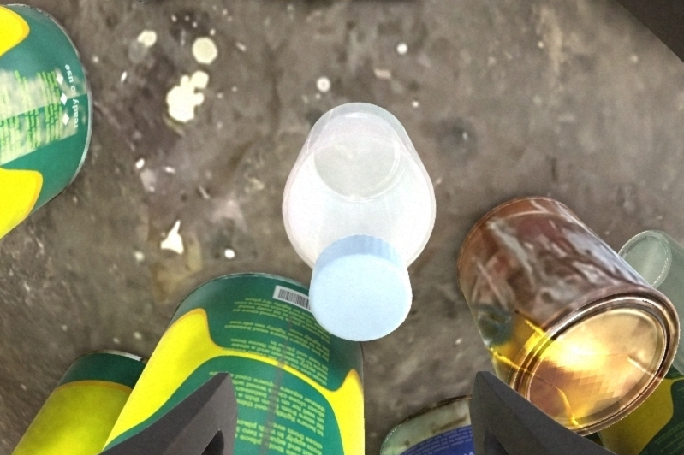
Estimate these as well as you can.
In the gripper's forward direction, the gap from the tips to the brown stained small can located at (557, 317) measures 7.6 cm.
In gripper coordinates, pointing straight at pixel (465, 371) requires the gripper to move down.
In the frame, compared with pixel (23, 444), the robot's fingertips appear higher.
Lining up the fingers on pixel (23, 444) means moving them 26.1 cm left and 17.6 cm down.
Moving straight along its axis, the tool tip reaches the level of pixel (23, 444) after 8.7 cm.
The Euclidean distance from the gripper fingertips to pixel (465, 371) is 29.2 cm.
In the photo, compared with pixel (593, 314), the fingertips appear lower.
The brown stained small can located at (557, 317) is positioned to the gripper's right.
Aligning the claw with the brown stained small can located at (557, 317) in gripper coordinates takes 9.4 cm right and 3.4 cm down.
